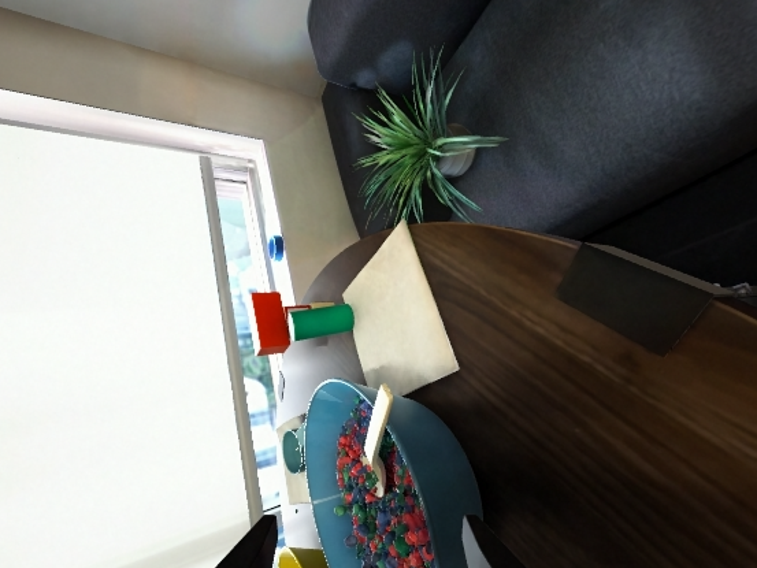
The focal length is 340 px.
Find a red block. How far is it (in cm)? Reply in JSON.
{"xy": [264, 315], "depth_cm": 33.5}
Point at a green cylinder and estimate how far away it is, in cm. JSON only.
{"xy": [300, 322], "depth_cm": 31.5}
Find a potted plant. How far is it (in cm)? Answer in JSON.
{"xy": [449, 148], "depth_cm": 87.5}
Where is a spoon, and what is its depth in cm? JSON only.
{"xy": [375, 422], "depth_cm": 18.3}
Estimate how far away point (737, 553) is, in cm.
11.8
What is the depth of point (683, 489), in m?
0.129
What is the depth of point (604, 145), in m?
0.721
